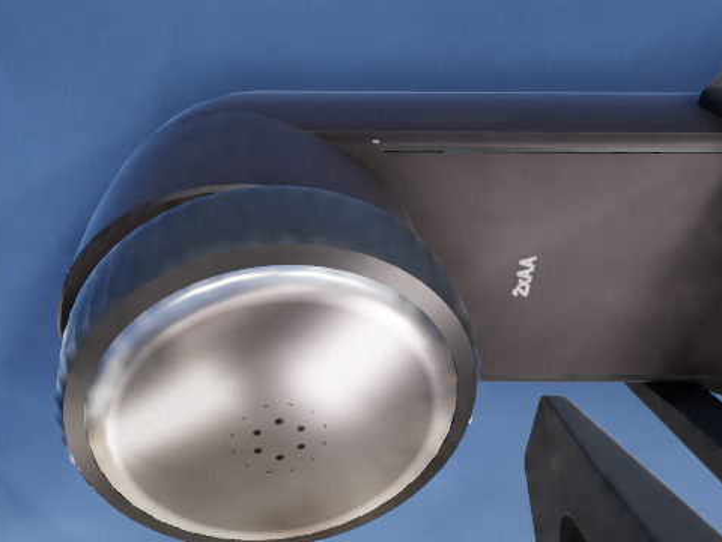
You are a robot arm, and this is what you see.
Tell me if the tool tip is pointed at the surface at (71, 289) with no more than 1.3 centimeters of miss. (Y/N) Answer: N
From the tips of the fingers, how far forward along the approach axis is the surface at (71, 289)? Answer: 1.4 centimeters
